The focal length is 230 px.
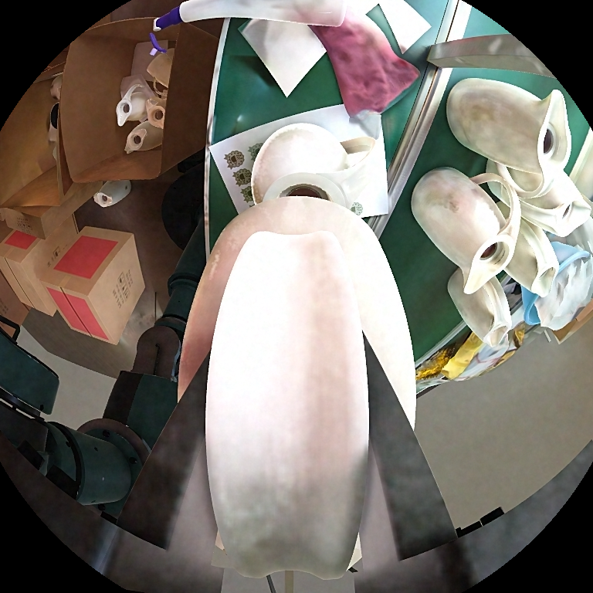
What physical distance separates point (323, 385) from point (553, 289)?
0.841 metres

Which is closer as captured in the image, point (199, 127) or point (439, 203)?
point (439, 203)

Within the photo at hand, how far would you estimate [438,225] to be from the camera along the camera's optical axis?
0.323m

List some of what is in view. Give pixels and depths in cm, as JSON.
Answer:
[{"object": "sheet", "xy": [283, 54], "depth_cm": 21.7}, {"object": "pink cloth", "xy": [384, 82], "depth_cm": 23.3}, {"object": "open white pitcher", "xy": [330, 170], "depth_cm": 21.1}, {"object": "jug", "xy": [137, 107], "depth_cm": 58.2}]

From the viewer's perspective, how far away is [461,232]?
0.279 meters

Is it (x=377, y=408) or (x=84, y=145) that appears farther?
(x=84, y=145)

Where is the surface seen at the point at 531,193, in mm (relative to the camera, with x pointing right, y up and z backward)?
(355, 156, -199)

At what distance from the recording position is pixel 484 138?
8.16 inches

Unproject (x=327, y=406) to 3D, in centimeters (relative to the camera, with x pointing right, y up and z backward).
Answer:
(0.4, -1.6, -3.0)

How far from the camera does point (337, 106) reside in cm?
28.4

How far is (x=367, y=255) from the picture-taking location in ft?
0.394

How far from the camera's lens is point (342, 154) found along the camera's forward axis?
9.70 inches

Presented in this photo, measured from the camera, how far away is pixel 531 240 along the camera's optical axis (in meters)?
0.266

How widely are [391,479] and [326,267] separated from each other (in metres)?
0.038

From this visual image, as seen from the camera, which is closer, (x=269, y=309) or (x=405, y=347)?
(x=269, y=309)

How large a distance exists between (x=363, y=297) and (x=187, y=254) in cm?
70.0

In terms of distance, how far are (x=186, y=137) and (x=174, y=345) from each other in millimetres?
771

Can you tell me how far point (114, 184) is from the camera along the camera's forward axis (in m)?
0.887
